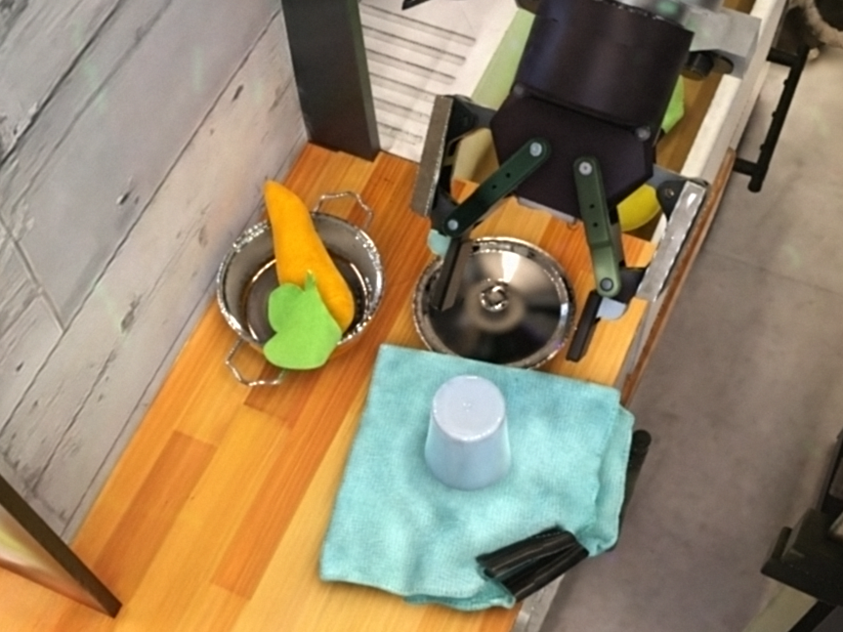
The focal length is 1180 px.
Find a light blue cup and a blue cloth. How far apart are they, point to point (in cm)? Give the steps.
Light blue cup: at (468, 406), depth ≈ 61.1 cm
Blue cloth: at (402, 500), depth ≈ 65.9 cm
Offset in the image plane ≈ 6.1 cm
Depth offset = 65.9 - 61.1 = 4.8 cm
Distance = √(offset in the image plane² + depth offset²) = √(6.1² + 4.8²) = 7.8 cm
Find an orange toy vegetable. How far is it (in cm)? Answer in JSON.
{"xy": [309, 316], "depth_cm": 65.7}
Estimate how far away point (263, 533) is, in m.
0.663
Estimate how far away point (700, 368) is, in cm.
133.8
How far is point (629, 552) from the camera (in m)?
1.249
